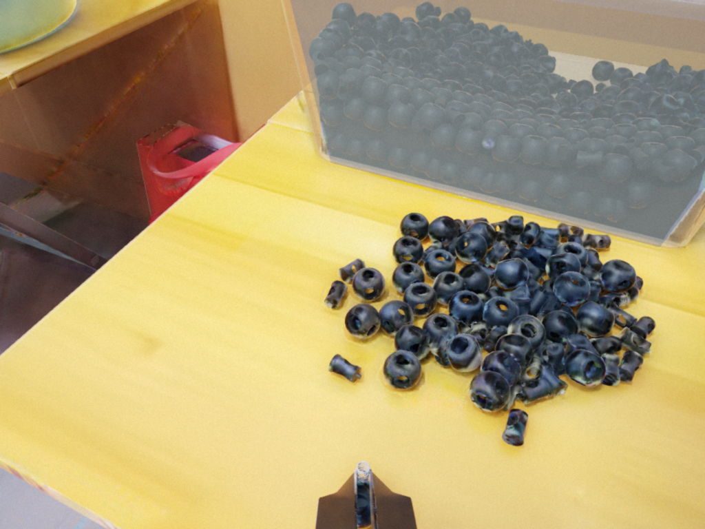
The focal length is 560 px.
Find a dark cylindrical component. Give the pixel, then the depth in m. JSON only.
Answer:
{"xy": [626, 369], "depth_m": 0.262}

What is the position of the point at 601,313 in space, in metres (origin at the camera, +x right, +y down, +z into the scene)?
(0.123, 0.024, 0.275)

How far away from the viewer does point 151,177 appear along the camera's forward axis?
2.746 ft

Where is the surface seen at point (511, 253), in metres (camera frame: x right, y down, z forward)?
(0.090, -0.006, 0.317)

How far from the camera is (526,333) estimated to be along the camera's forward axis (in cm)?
28.3

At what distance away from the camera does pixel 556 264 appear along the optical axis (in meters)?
0.31

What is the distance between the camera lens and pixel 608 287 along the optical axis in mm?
293

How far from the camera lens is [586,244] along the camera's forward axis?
13.04 inches

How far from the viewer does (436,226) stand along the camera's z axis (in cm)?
32.7

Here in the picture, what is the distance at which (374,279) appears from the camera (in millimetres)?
296

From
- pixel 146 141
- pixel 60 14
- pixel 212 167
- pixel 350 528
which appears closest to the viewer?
pixel 350 528

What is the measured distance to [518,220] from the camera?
33.2cm

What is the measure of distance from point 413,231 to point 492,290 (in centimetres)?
6.9

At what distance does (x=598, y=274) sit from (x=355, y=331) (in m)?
0.14

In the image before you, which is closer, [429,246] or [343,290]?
[343,290]

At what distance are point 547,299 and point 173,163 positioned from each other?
2.075 feet

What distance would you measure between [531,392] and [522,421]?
0.66 inches

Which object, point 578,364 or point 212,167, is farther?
point 212,167
